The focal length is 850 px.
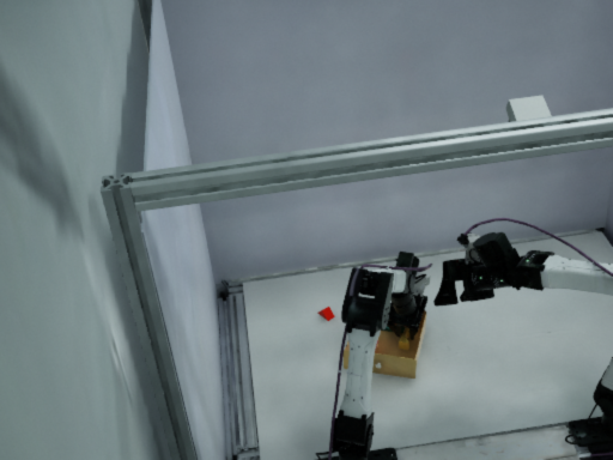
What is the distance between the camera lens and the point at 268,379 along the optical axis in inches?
87.07

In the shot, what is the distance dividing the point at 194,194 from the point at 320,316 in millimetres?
1291

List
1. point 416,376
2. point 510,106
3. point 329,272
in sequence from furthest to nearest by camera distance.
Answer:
point 329,272
point 416,376
point 510,106

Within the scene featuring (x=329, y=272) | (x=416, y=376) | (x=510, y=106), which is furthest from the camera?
(x=329, y=272)

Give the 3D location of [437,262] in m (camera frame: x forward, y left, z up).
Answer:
(2.546, -0.391, -0.098)

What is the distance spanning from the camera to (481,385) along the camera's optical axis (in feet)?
6.994

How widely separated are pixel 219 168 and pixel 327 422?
42.49 inches

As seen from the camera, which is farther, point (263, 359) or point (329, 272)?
point (329, 272)

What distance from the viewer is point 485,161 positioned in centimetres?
117.3

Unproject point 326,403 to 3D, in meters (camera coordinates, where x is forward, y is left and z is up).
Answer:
(2.127, -0.049, -0.431)

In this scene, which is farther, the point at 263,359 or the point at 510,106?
the point at 263,359

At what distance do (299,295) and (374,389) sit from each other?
0.435 m

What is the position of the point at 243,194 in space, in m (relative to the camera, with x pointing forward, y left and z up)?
(1.157, 0.085, 0.048)

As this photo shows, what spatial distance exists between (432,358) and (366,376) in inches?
16.89

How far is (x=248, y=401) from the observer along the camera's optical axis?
2168 mm

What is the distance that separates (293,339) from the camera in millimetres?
2326

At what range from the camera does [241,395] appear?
2.189m

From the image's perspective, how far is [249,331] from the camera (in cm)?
236.9

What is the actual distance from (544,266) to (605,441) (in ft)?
1.481

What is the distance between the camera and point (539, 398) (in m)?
2.081

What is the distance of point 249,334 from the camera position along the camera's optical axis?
7.733 ft

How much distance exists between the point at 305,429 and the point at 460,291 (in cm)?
65.0

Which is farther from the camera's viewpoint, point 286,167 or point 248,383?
point 248,383
